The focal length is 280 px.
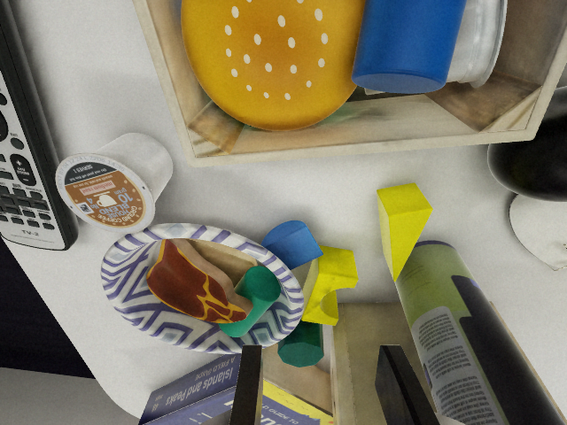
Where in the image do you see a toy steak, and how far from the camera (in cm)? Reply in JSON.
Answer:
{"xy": [177, 270], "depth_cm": 21.0}

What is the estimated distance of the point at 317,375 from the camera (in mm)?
327

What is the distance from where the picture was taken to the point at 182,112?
0.343ft

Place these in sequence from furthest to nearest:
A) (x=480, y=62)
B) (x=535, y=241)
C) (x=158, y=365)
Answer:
1. (x=158, y=365)
2. (x=535, y=241)
3. (x=480, y=62)

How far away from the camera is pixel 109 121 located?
0.17m

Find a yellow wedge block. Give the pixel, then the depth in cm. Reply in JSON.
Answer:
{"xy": [400, 204], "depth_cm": 17.1}

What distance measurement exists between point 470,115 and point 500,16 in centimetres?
3.2

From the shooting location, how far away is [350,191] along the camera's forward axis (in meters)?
0.19

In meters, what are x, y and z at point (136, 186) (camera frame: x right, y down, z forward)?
(-0.075, -0.013, 0.145)

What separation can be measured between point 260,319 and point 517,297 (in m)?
0.22

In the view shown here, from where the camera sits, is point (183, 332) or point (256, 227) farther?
point (183, 332)

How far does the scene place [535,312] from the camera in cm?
25.4

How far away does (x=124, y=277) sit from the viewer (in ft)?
0.69

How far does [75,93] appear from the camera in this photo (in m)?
0.16

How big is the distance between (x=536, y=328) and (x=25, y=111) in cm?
42.7

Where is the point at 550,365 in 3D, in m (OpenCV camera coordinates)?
(0.287, 0.164, 0.305)

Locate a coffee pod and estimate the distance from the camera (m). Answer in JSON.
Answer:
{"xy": [127, 178], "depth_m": 0.143}

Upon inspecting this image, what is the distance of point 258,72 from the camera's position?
10.1cm

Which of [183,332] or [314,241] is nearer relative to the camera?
[314,241]

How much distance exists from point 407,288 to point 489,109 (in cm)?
12.7
